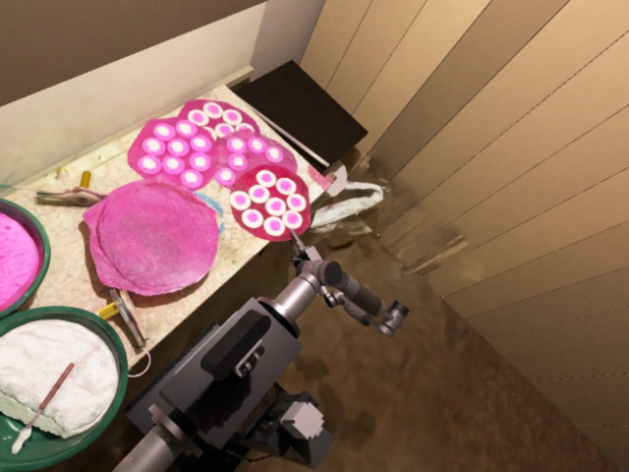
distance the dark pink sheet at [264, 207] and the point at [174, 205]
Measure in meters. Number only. 0.36
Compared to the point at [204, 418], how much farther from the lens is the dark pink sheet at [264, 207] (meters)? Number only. 0.72
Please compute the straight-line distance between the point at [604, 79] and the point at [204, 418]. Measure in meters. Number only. 1.74
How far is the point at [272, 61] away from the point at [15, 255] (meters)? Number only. 1.48
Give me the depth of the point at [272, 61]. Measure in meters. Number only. 1.99
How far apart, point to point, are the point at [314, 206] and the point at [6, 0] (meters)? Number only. 1.50
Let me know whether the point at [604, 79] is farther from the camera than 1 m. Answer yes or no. yes
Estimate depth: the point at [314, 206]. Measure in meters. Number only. 2.11
